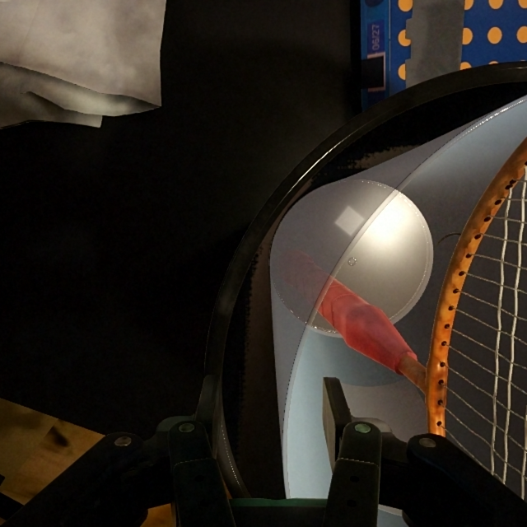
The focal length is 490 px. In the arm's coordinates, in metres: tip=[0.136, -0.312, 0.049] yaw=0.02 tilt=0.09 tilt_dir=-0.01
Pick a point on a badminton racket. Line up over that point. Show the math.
Badminton racket: pixel (359, 326)
Where the gripper would land: (250, 303)
Offset right in the picture ≈ 0.057 m
Offset up in the picture ≈ 0.003 m
Picture right, in the arm's axes = (cos(yaw), sin(yaw)) = (cos(0.02), sin(0.02)) = (1.000, 0.020)
Picture up, in the arm's axes = (-sin(yaw), cos(yaw)) = (-0.020, 1.000)
Move = offset right × picture right + offset up × picture up = 0.057 × (1.000, 0.020) + 0.003 × (-0.020, 1.000) = (0.057, 0.004) m
New position = tip + move = (0.136, -0.312) + (0.057, 0.004) = (0.193, -0.308) m
Length of the move = √(0.057² + 0.004²) = 0.057 m
Lined up already (within 0.02 m)? 0.057 ≥ 0.02, so no
